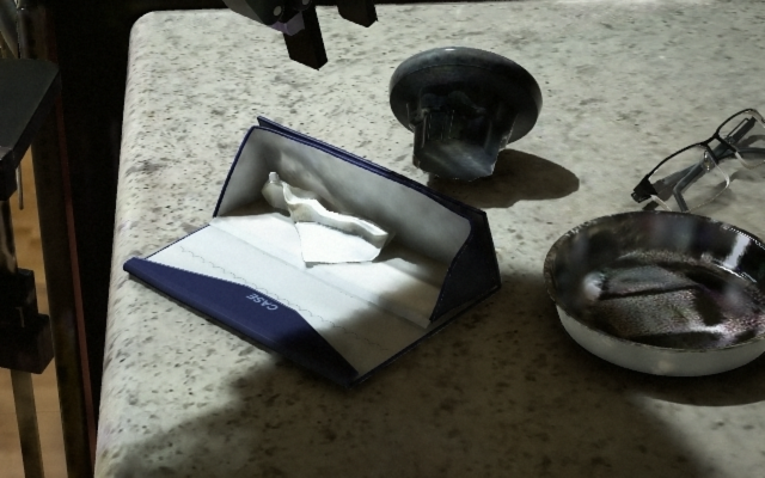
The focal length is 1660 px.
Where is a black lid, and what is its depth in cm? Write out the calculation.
Location: (487, 99)
Opposite edges: (413, 133), (532, 76)
Apparent span = √((532 - 413)² + (133 - 76)²) = 132 px
Real span ≈ 7.8 cm
Depth = focal length × real span / apparent span = 1660 × 7.8 / 132 = 98.1 cm
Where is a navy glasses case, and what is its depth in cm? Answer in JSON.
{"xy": [384, 310], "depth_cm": 88.5}
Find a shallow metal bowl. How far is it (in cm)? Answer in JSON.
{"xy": [696, 268], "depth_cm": 91.8}
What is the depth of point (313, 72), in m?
1.137
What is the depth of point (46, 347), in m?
1.032
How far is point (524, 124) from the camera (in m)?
1.008
